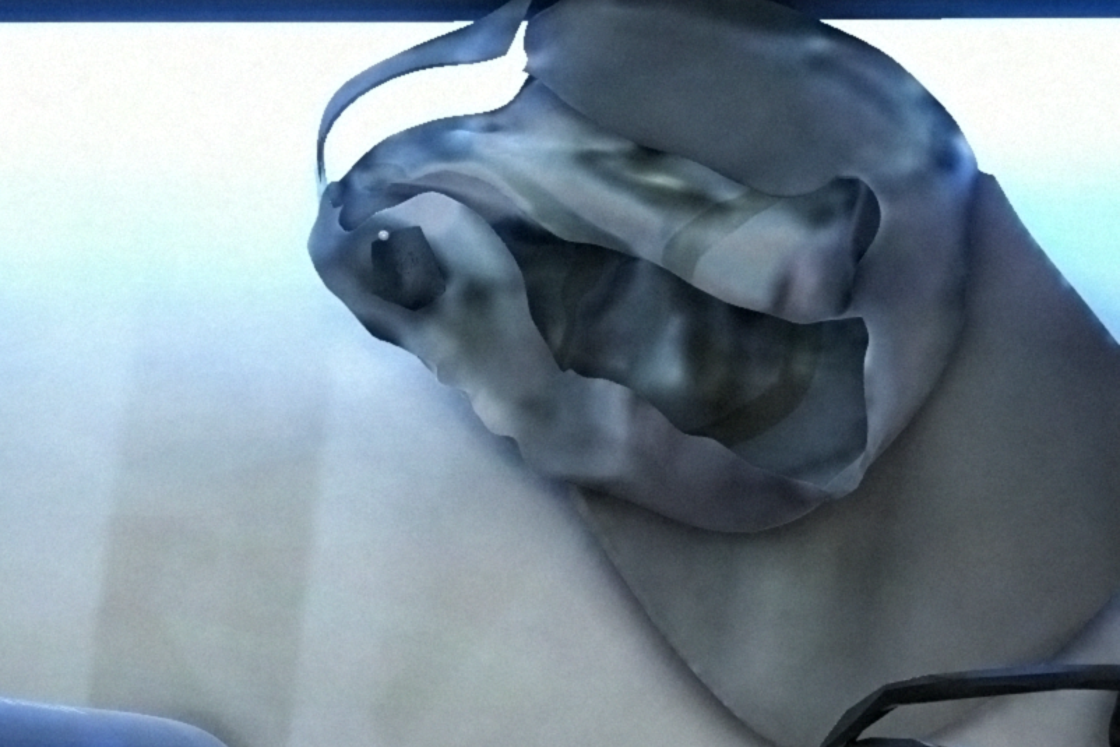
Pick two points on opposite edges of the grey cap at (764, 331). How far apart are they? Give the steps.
Physical size ≈ 27.3 cm
Edges: (470, 23), (1062, 644)
Size in the image = √((1062 − 470)² + (644 − 23)²) = 858 px
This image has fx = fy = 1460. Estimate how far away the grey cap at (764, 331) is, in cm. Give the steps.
Depth = focal length × physical size ÷ size in the image = 1460 × 27.3 ÷ 858 = 46.5 cm
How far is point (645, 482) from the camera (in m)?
0.468
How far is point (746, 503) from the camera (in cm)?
45.6
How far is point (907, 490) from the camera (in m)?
0.459
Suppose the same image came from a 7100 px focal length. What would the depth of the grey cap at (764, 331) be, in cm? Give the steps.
Depth = focal length × physical size ÷ size in the image = 7100 × 27.3 ÷ 858 = 225.9 cm
